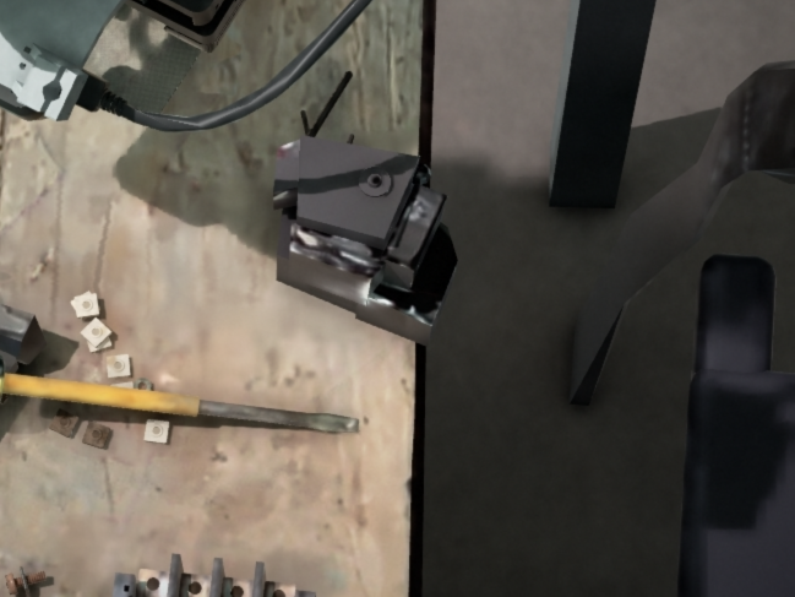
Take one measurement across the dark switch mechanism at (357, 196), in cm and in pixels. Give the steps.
Actual size ≈ 8.1 cm
Edge pixels: (275, 164), (449, 232)
Apparent size = √((449 - 275)² + (232 - 164)²) = 187 px
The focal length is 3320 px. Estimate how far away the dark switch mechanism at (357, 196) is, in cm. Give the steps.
Distance from the camera = focal length · actual size / apparent size = 3320 · 8.1 / 187 = 143.8 cm
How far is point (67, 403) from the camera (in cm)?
137.1
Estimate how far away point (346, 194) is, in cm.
133.6
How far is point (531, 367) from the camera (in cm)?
208.9
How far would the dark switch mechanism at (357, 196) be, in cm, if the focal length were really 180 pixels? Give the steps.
Distance from the camera = focal length · actual size / apparent size = 180 · 8.1 / 187 = 7.8 cm
